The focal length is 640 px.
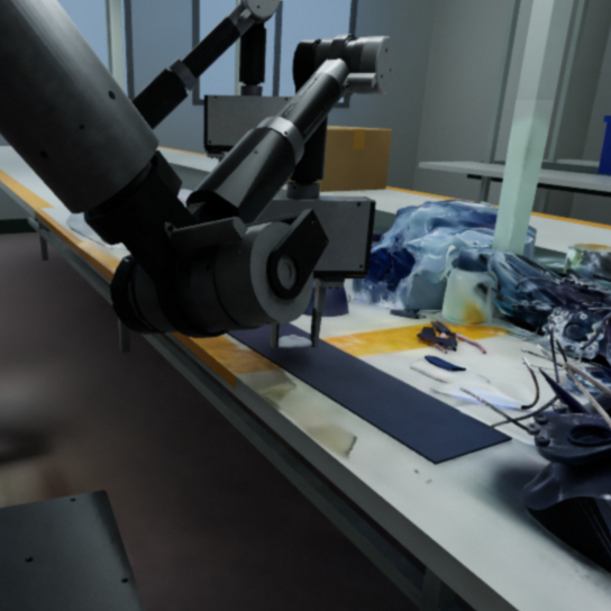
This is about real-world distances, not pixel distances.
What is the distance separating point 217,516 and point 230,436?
0.460 m

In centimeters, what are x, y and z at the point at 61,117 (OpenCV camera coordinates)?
(-12.2, -9.3, 31.8)

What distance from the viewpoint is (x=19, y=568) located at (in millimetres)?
876

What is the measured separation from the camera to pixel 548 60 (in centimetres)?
90.7

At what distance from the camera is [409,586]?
1174 mm

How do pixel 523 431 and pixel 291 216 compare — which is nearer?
pixel 291 216

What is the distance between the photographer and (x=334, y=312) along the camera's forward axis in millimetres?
965

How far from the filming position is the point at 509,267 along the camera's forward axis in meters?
0.956

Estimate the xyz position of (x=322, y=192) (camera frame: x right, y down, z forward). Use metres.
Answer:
(0.052, -0.409, 2.461)

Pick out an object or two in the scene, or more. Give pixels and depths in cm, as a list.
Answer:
- dark mat (446,434): 61.4 cm
- tall square post (519,188): 94.8 cm

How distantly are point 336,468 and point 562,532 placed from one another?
0.609ft

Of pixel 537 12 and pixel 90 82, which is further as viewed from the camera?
pixel 537 12

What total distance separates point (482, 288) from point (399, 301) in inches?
5.00

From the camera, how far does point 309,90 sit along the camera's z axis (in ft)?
2.013

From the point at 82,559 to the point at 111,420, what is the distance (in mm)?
1298

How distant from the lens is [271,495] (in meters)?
1.787

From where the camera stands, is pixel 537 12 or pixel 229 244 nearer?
pixel 229 244

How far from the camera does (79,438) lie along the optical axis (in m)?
2.020
